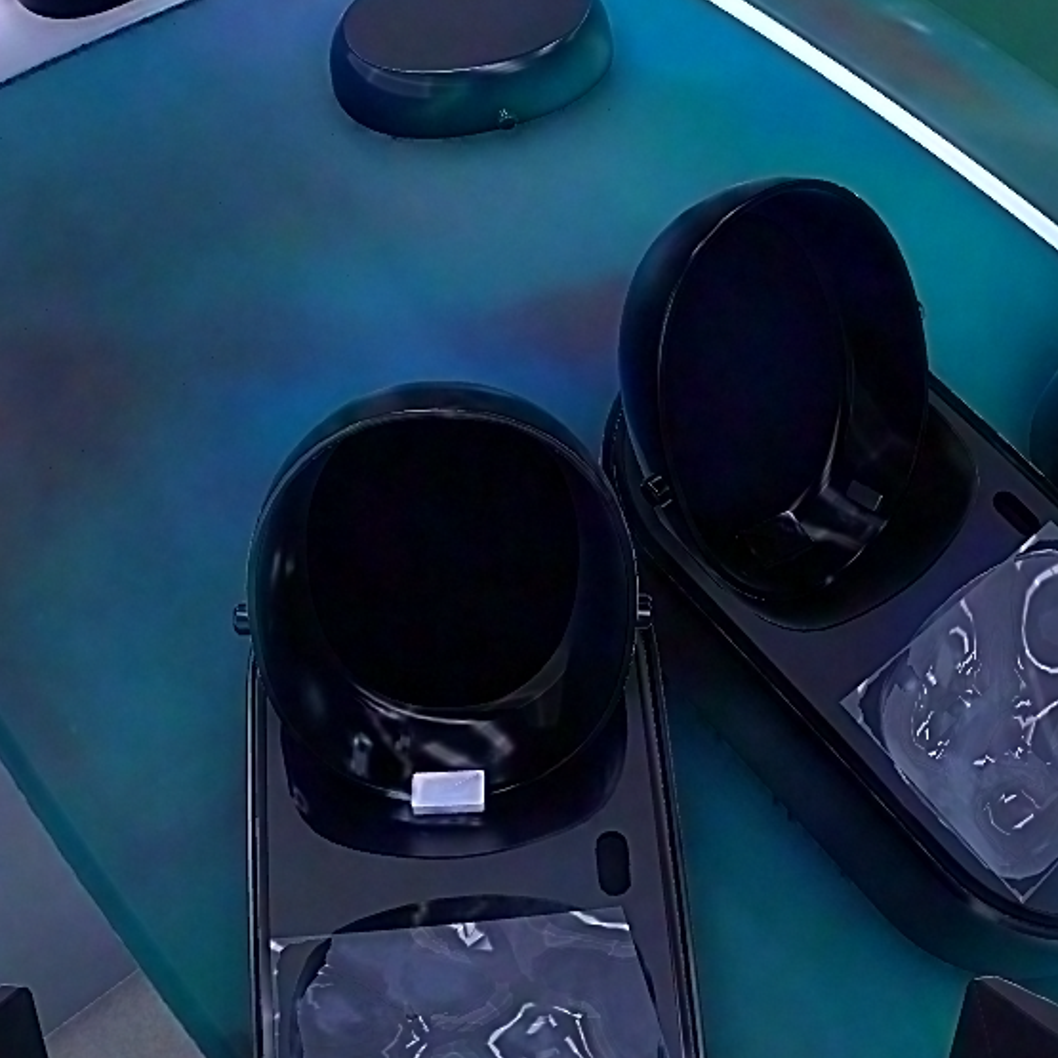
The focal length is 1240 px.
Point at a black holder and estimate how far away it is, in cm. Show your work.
Pixel: (481, 1051)
Edge pixels: (249, 990), (697, 966)
Apparent span = √((697 - 249)² + (990 - 966)²) = 449 px
Actual span ≈ 8.8 cm
Distance from the camera = focal length · actual span / apparent span = 1240 · 8.8 / 449 = 24.3 cm
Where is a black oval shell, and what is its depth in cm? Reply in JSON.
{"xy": [376, 641], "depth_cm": 26.7}
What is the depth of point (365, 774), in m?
0.265
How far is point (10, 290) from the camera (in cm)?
36.8
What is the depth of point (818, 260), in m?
0.271
